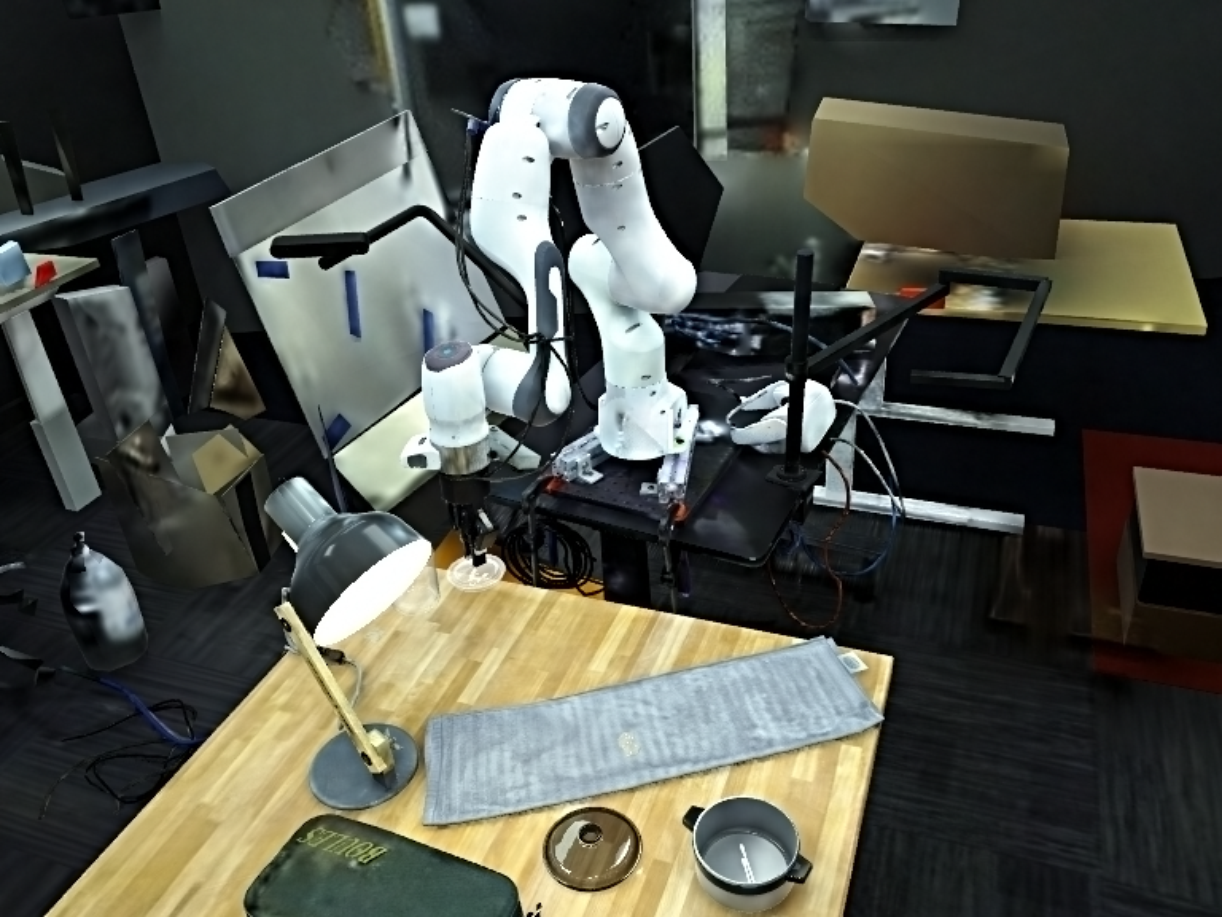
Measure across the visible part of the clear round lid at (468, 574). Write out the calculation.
True span ~ 9.3 cm
Edges: (447, 576), (505, 571)
Apparent span = sqrt((505 - 447)**2 + (576 - 571)**2) = 58 px
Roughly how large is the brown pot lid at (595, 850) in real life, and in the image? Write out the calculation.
True span ~ 12.6 cm
Edges: (540, 850), (642, 850)
Apparent span = 642 - 540 = 102 px
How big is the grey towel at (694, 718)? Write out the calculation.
True span ~ 62.4 cm
Edges: (426, 774), (860, 685)
Apparent span = sqrt((860 - 426)**2 + (774 - 685)**2) = 443 px
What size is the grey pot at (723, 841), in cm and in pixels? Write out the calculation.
True span ~ 13.3 cm
Edges: (734, 796), (765, 908)
Apparent span = sqrt((765 - 734)**2 + (908 - 796)**2) = 116 px
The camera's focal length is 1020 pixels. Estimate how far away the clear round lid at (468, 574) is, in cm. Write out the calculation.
Depth = focal length * true span / apparent span = 1020 * 9.3 / 58 = 163.6 cm
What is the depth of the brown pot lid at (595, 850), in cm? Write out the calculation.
Depth = focal length * true span / apparent span = 1020 * 12.6 / 102 = 126.0 cm
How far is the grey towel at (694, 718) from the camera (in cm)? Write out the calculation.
Depth = focal length * true span / apparent span = 1020 * 62.4 / 443 = 143.7 cm
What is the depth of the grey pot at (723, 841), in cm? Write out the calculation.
Depth = focal length * true span / apparent span = 1020 * 13.3 / 116 = 116.9 cm
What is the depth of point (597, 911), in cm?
119.3
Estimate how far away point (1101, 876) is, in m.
2.011
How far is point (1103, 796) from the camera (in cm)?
217.1
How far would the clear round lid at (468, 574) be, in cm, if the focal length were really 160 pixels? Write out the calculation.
Depth = focal length * true span / apparent span = 160 * 9.3 / 58 = 25.7 cm
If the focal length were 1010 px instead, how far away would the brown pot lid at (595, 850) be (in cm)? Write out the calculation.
Depth = focal length * true span / apparent span = 1010 * 12.6 / 102 = 124.8 cm
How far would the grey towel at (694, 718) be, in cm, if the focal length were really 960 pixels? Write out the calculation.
Depth = focal length * true span / apparent span = 960 * 62.4 / 443 = 135.2 cm
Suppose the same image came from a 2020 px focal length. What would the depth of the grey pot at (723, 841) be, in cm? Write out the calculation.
Depth = focal length * true span / apparent span = 2020 * 13.3 / 116 = 231.6 cm
